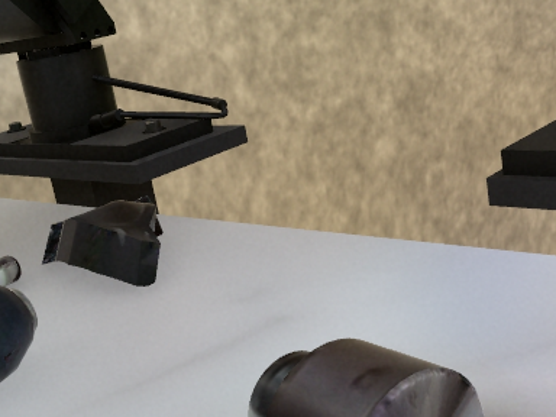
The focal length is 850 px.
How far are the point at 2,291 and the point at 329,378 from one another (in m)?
0.14

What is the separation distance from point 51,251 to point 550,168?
21.4cm

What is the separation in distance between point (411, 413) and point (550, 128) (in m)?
0.25

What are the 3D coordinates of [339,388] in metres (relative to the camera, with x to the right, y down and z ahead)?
(0.011, 0.033, 0.159)

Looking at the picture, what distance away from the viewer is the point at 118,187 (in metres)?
0.61

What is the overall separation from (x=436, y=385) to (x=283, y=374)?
37mm

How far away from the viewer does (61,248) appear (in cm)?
35.0

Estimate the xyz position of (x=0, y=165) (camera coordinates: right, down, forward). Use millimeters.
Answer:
(-206, -32, 627)

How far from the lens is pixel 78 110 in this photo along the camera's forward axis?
0.58 metres

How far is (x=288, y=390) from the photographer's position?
0.17m

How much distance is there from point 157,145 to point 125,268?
22.2 centimetres

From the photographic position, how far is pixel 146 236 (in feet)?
1.11

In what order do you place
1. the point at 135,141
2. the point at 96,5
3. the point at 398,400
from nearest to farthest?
the point at 398,400 < the point at 135,141 < the point at 96,5

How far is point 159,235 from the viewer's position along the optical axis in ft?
1.25

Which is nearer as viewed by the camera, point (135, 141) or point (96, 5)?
point (135, 141)

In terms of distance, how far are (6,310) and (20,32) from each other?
1.163 feet

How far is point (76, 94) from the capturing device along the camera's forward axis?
1.910 ft

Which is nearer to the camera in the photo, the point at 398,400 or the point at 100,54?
the point at 398,400

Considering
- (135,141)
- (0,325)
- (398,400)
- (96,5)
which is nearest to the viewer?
(398,400)

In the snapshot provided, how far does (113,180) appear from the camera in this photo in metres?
0.53

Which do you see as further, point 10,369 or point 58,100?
point 58,100

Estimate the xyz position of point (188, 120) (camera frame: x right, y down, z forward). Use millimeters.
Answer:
(-60, -59, 572)

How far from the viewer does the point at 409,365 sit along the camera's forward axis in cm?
15.9
